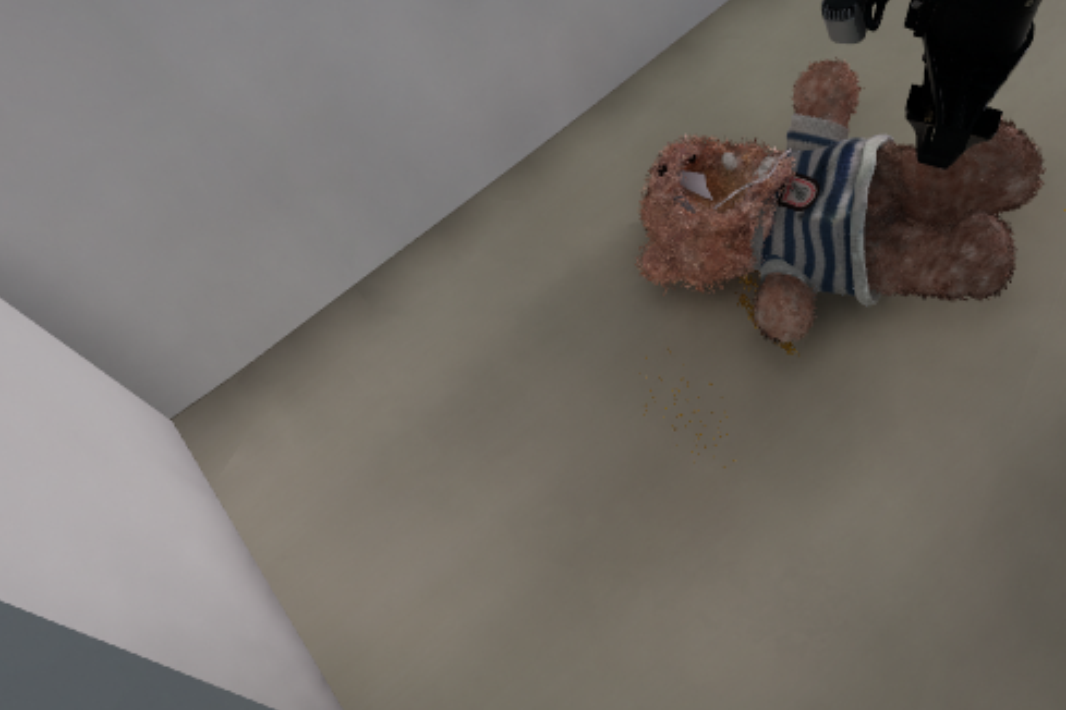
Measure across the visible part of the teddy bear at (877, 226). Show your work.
Actual span ≈ 25.6 cm
Edge pixels: (662, 149), (1011, 275)
Apparent span = √((1011 - 662)² + (275 - 149)²) = 371 px
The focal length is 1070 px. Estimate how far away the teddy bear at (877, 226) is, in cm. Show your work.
Distance = focal length · actual span / apparent span = 1070 · 25.6 / 371 = 73.8 cm
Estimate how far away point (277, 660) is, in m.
0.694
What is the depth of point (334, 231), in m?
0.876
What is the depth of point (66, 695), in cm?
50.5
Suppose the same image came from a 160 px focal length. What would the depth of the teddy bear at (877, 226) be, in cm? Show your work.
Distance = focal length · actual span / apparent span = 160 · 25.6 / 371 = 11.0 cm
